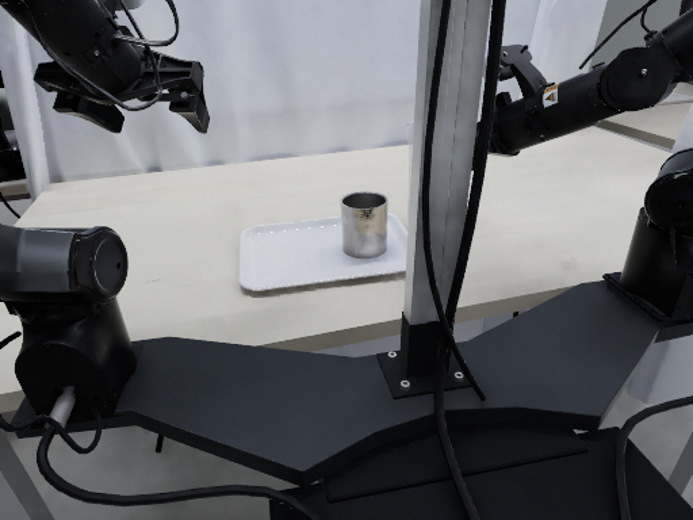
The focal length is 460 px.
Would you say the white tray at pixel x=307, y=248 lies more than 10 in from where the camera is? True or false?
true
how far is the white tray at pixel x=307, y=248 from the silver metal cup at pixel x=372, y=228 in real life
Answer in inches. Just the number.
4.6
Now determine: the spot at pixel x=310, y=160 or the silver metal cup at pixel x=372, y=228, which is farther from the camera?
spot at pixel x=310, y=160
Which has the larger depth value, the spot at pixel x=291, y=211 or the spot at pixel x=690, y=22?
spot at pixel x=291, y=211
